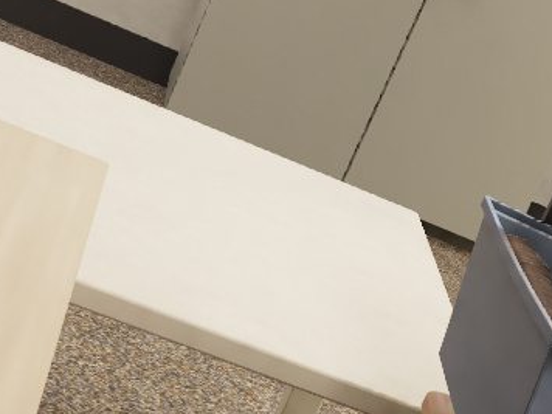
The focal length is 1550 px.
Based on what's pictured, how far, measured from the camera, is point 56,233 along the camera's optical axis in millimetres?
957

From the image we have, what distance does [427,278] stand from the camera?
1582 mm

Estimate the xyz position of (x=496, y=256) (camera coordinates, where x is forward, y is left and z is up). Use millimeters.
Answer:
(996, -143, -32)

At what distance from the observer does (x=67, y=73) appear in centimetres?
174.7

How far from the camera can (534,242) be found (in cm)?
106.5

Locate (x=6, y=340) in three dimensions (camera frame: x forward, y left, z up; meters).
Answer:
(0.786, 0.132, -0.066)

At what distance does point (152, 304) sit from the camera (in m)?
1.20

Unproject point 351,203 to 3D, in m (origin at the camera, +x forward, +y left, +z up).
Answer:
(1.735, -0.084, 0.003)

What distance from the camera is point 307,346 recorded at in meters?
1.25

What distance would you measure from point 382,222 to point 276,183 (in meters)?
0.13

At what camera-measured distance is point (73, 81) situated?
1727mm

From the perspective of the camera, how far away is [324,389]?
47.99 inches

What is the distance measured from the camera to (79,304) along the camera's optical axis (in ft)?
3.92
